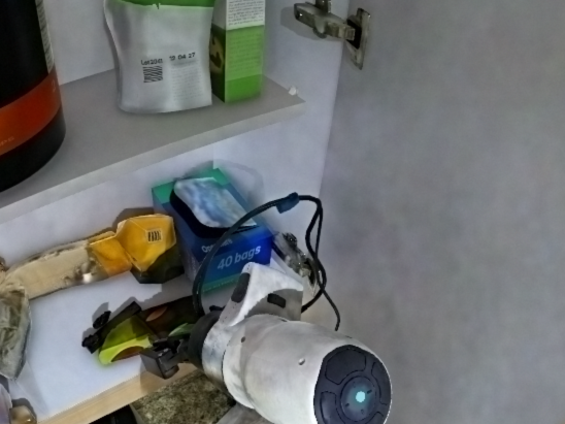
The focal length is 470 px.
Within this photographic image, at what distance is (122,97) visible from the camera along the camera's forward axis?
531mm

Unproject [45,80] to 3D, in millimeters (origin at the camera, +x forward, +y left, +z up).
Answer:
(406, 221, 132)

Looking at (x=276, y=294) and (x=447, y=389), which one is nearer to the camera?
(x=447, y=389)

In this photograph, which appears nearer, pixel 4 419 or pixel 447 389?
pixel 447 389

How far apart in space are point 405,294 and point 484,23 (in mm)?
261

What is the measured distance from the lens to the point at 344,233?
0.568 meters

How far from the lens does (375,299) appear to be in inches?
20.05

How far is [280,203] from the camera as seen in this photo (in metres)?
0.428

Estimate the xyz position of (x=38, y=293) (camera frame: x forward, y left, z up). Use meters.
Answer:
(0.680, 0.389, -0.125)

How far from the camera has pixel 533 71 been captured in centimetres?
25.9

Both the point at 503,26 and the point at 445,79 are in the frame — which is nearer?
the point at 503,26

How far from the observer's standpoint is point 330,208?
60.0 cm

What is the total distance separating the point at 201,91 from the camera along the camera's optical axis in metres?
0.541

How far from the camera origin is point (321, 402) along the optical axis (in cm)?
29.3

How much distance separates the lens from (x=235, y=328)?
1.332 ft

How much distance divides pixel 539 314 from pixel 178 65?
431mm

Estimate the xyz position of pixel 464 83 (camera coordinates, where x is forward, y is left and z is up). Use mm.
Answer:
(325, -134, 96)

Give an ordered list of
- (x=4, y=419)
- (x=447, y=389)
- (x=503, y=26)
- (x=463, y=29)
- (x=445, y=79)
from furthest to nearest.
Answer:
(x=4, y=419) > (x=447, y=389) > (x=445, y=79) > (x=463, y=29) > (x=503, y=26)

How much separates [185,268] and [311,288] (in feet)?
0.691

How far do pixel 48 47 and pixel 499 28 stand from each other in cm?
39.1

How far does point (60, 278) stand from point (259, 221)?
1.097 ft

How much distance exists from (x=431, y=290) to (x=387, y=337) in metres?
0.112

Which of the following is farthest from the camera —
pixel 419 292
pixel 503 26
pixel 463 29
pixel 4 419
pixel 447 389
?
pixel 4 419
